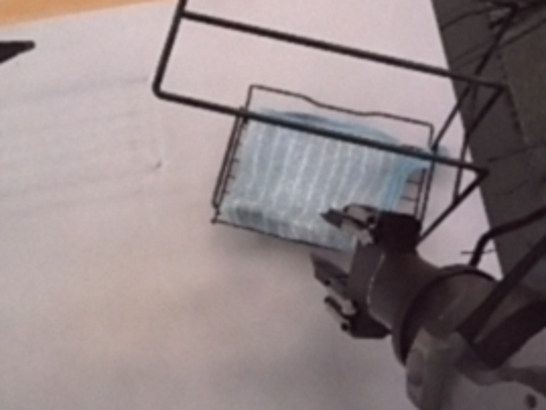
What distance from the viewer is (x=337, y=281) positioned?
1.331ft

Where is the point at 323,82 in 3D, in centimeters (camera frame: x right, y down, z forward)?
(5.9, -13.3, 60.2)

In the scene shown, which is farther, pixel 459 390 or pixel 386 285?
pixel 386 285

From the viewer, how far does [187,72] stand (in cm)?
62.0

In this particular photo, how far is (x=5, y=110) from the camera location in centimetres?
62.4

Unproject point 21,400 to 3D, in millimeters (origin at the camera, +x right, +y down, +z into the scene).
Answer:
(-243, 192, 524)

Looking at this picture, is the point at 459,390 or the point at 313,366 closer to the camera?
the point at 459,390

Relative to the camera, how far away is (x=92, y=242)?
0.568m

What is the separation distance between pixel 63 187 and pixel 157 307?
0.545 ft

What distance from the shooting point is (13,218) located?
0.584 meters

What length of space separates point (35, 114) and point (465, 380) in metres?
0.563

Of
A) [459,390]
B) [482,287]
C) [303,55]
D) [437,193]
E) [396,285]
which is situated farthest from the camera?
[303,55]

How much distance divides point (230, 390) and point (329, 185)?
8.69 inches

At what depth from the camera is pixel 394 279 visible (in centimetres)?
31.2

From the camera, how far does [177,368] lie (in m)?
0.520

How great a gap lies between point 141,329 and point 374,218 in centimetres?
29.6

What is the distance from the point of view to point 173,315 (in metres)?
0.536
